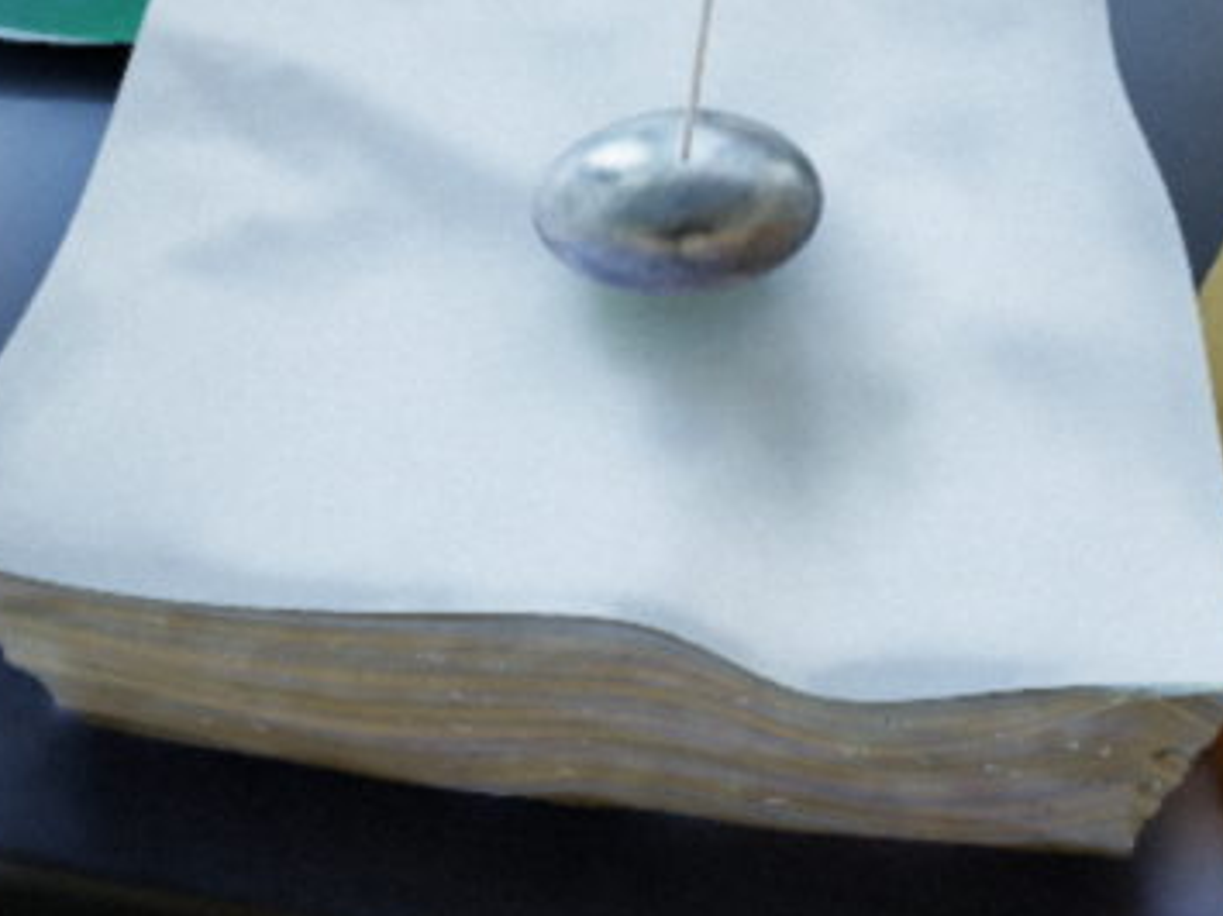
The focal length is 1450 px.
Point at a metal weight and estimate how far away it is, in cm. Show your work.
Location: (652, 222)
Opposite edges: (533, 201), (822, 201)
Span in the image = 822 - 533 = 289 px
Physical span: about 4.1 cm
Depth = focal length * physical span / span in the image = 1450 * 4.1 / 289 = 20.6 cm
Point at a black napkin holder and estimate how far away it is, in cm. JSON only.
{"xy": [67, 810], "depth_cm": 21.0}
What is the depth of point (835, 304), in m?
0.217
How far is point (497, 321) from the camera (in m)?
0.212
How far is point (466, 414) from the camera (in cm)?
20.2
